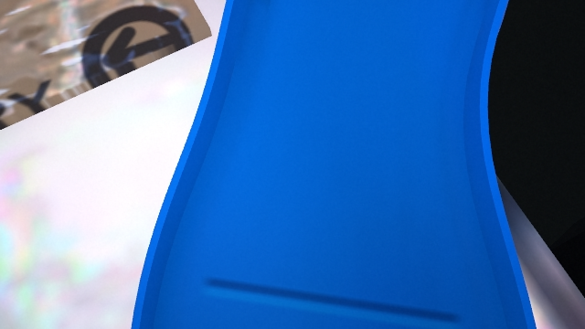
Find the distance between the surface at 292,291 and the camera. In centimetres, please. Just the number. 13
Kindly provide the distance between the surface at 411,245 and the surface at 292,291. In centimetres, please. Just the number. 3
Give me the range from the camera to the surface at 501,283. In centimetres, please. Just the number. 13
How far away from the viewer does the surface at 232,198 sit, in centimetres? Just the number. 14
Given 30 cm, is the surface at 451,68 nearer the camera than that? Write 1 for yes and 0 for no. 1
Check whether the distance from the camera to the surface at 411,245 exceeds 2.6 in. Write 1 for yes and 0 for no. 1
